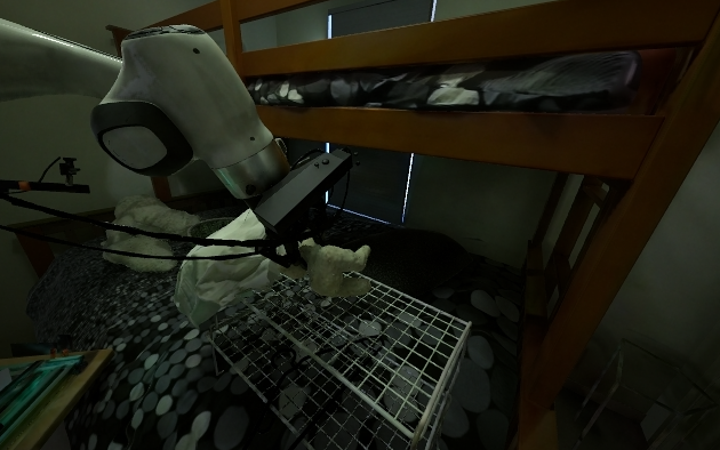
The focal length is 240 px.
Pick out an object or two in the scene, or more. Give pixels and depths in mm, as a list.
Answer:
- white teddy bear [332, 265]: 392 mm
- wire shelf [426, 414]: 271 mm

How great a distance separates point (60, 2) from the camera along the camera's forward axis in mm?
1133

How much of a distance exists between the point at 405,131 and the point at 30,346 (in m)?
1.189

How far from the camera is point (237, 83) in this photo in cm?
25.8

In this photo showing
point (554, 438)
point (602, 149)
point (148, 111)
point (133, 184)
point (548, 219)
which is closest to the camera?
point (148, 111)

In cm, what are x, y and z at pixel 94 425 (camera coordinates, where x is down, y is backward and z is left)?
(55.1, -65.9, 73.0)

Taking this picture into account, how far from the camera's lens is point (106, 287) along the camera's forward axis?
99.9cm

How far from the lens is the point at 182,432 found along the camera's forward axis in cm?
57.2

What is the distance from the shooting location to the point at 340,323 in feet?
2.881

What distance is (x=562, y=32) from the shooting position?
1.193 ft

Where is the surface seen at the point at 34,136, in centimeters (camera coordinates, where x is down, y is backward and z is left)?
(-43.6, -117.3, 159.4)

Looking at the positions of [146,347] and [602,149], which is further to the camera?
[146,347]

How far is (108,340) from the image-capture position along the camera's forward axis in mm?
796

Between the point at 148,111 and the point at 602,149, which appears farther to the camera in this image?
the point at 602,149

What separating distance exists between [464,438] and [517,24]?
2.849 feet

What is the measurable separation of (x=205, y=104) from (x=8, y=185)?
94.3 cm

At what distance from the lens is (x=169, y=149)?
0.256 metres

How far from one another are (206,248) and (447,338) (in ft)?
2.494
